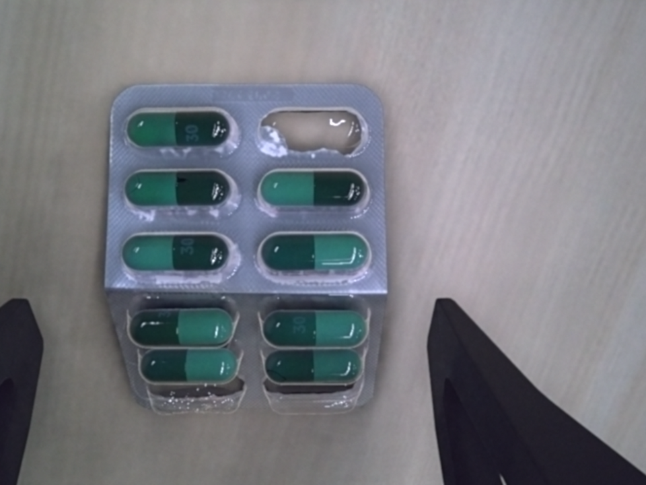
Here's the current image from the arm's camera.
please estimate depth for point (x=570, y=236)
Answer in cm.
15.1
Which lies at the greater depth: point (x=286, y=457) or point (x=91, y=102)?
point (x=286, y=457)
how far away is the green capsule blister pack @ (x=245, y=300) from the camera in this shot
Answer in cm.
13.1
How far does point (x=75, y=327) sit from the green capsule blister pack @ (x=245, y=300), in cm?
4.6
